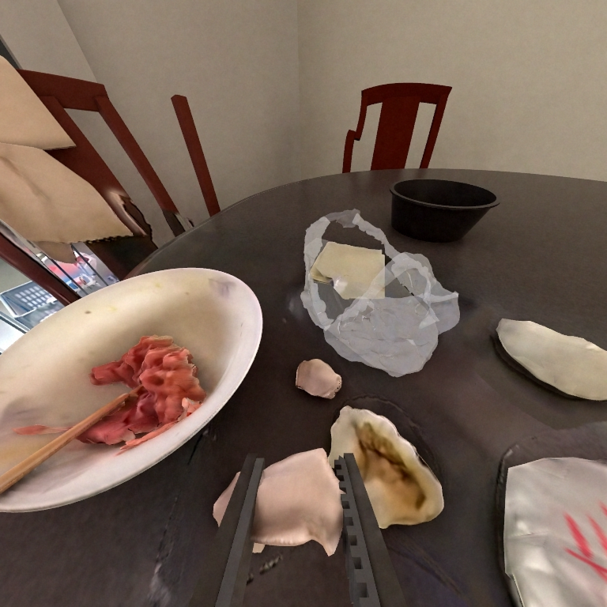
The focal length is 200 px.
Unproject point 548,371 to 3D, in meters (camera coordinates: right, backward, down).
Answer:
(0.199, -0.162, 0.056)

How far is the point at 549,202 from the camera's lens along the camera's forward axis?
48.2 cm

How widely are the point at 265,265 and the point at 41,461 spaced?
0.26m

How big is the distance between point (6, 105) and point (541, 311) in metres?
1.00

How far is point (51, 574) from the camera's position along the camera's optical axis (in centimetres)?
10.5

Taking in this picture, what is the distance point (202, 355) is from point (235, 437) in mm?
80

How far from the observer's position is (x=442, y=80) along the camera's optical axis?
3.746 feet

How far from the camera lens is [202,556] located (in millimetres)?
108

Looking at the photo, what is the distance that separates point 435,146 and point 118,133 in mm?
1686

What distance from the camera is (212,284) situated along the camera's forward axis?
0.20 metres

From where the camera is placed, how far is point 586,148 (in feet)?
3.38

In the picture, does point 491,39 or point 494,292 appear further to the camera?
point 491,39

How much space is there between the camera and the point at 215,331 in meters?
0.20

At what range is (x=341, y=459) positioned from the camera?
7.1 cm

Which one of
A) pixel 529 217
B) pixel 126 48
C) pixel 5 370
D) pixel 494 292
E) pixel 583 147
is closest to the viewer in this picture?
pixel 5 370

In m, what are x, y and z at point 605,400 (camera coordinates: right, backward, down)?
(0.232, -0.153, 0.074)

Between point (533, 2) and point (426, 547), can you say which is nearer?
point (426, 547)
